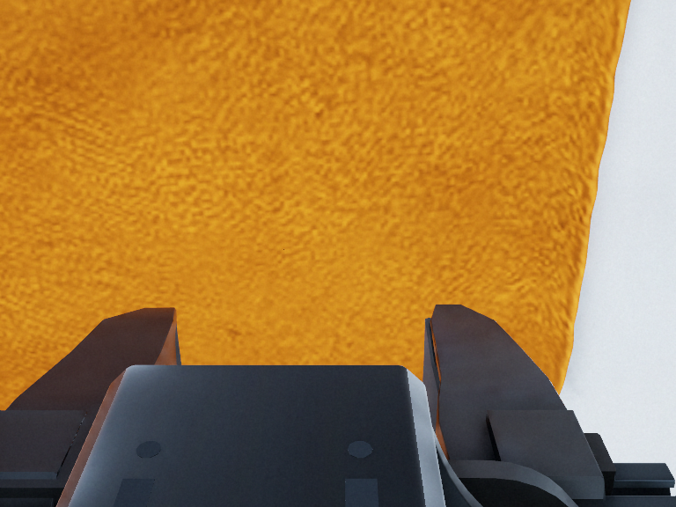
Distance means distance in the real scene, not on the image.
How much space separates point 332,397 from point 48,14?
5.36 inches

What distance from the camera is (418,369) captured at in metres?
0.22

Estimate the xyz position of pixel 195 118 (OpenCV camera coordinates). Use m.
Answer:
(-0.032, -0.031, 0.184)

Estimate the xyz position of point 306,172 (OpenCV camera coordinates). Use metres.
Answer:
(-0.007, -0.019, 0.191)

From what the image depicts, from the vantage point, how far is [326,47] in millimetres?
178

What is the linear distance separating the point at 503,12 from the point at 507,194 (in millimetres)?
43

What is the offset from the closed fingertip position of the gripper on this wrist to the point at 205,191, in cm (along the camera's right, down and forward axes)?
(-2.5, -3.1, 4.9)

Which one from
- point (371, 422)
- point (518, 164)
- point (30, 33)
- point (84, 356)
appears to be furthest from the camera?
point (518, 164)

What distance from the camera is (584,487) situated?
92mm

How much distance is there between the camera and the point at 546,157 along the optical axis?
19.3 centimetres

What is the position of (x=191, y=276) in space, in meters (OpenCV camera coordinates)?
(-0.037, 0.006, 0.200)

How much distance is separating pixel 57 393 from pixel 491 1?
0.406ft

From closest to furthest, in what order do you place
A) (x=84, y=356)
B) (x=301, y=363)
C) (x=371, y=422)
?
(x=371, y=422), (x=84, y=356), (x=301, y=363)

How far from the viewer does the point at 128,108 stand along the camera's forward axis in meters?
0.18

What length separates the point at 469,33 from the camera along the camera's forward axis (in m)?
0.18

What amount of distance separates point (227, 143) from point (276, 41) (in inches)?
1.02

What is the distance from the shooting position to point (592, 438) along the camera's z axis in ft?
0.35

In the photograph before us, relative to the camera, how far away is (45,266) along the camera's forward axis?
0.20 meters

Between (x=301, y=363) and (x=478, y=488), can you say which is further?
(x=301, y=363)

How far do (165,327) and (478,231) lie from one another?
98mm

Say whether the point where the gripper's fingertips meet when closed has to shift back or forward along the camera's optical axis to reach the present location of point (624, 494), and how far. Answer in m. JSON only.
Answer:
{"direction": "back", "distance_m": 0.038}

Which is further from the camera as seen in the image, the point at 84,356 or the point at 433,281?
the point at 433,281

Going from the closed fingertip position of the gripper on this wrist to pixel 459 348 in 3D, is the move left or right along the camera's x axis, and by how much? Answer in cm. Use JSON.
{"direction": "right", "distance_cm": 2.5}

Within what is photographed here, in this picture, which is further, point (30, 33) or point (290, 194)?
point (290, 194)

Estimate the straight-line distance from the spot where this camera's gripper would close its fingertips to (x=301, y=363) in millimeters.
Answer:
72

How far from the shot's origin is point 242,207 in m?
0.19

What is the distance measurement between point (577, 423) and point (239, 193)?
111 millimetres
